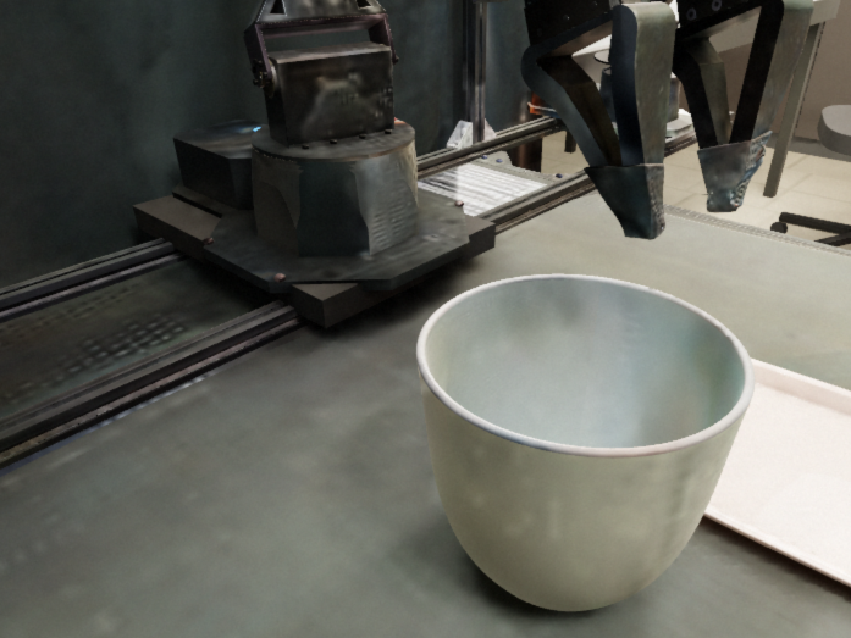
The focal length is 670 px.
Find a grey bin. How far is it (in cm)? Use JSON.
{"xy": [636, 442], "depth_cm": 31.9}
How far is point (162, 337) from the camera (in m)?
0.48
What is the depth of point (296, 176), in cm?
46.5
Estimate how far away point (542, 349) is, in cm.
32.1
